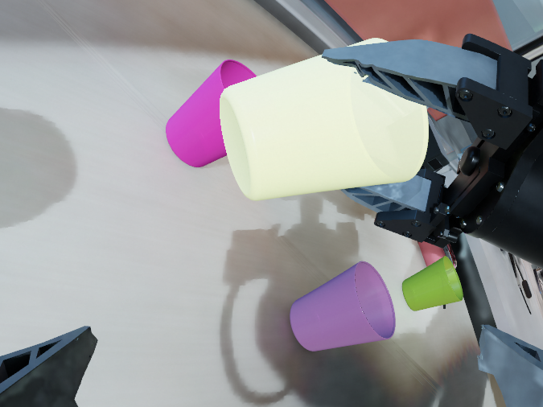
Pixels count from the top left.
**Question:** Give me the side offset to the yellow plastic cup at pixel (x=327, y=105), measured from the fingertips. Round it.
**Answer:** Right 2 cm

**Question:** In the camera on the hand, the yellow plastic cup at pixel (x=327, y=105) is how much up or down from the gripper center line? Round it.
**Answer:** Up 5 cm

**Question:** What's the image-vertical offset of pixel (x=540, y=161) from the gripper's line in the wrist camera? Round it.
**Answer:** Up 3 cm

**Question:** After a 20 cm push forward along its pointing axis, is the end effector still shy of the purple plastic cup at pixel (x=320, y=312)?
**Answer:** Yes

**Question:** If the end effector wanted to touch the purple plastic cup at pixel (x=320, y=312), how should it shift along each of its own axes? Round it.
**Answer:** Right 4 cm, down 14 cm and forward 29 cm

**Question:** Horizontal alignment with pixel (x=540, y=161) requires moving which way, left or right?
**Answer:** Right

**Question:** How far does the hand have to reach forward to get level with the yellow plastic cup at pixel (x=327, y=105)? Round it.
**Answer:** About 11 cm

